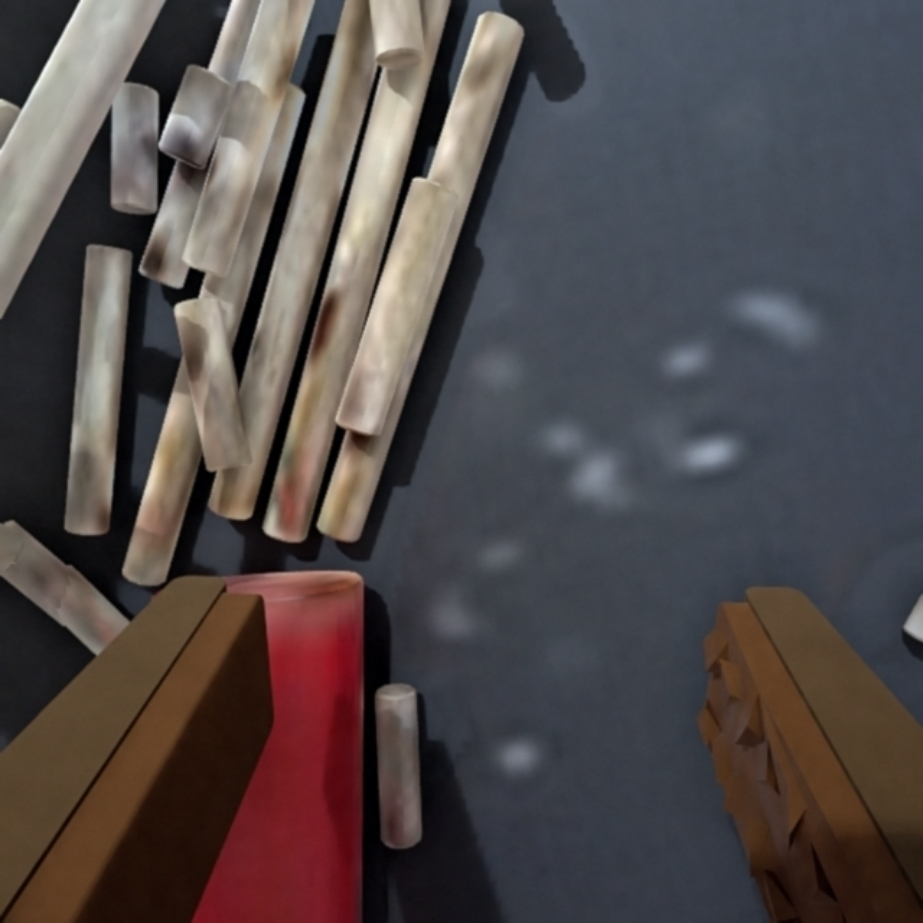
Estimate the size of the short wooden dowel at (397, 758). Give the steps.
Actual span ≈ 1.9 cm
Edges: (395, 683), (401, 847)
Apparent span = √((401 − 395)² + (847 − 683)²) = 164 px
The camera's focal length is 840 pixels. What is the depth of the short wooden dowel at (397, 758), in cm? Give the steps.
Depth = focal length × actual span / apparent span = 840 × 1.9 / 164 = 9.7 cm
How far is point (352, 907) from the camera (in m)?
0.095
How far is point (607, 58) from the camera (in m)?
0.091
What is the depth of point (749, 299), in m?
0.090
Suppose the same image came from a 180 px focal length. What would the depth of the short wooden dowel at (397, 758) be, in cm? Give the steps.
Depth = focal length × actual span / apparent span = 180 × 1.9 / 164 = 2.1 cm
